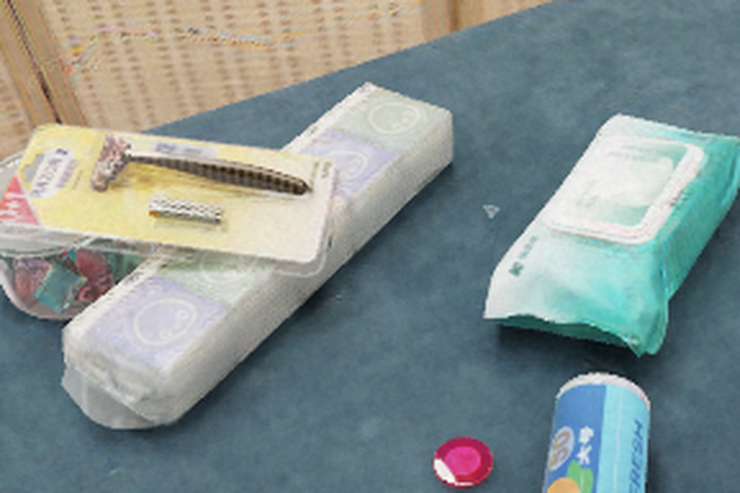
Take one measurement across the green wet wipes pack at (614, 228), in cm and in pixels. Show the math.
Real span ~ 8.9 cm
Edges: (552, 197), (690, 266)
Span in the image = sqrt((690 - 552)**2 + (266 - 197)**2) = 154 px
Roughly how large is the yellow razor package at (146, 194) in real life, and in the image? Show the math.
Real span ~ 18.5 cm
Edges: (10, 178), (328, 217)
Span in the image = sqrt((328 - 10)**2 + (217 - 178)**2) = 320 px
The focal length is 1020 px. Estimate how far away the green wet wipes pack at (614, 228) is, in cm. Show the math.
Depth = focal length * real span / span in the image = 1020 * 8.9 / 154 = 58.9 cm
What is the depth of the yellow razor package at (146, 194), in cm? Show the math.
Depth = focal length * real span / span in the image = 1020 * 18.5 / 320 = 59.0 cm
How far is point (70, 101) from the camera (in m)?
1.231
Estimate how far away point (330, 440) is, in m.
0.537
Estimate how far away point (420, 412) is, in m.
0.546
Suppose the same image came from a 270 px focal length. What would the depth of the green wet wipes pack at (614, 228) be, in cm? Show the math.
Depth = focal length * real span / span in the image = 270 * 8.9 / 154 = 15.6 cm
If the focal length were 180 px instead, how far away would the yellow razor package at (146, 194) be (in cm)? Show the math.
Depth = focal length * real span / span in the image = 180 * 18.5 / 320 = 10.4 cm
